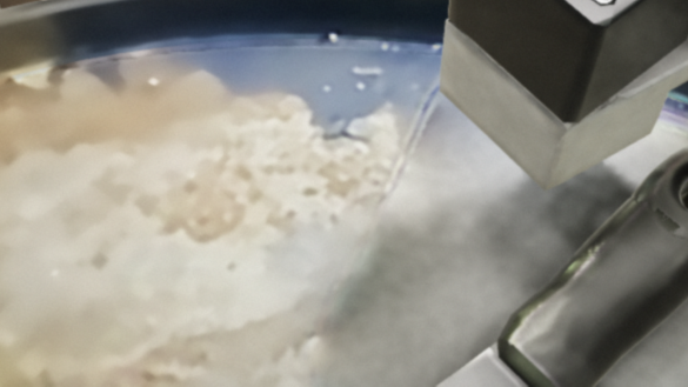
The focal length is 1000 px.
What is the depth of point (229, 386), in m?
0.268
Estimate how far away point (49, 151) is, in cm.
31.1
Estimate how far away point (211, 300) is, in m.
0.283
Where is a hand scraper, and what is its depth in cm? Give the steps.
Position in the image: (607, 291)
Edge pixels: (577, 250), (654, 328)
Apparent span = √((654 - 577)² + (328 - 250)²) = 110 px
Real span ≈ 2.9 cm
Distance from the camera = focal length × real span / apparent span = 1000 × 2.9 / 110 = 26.4 cm
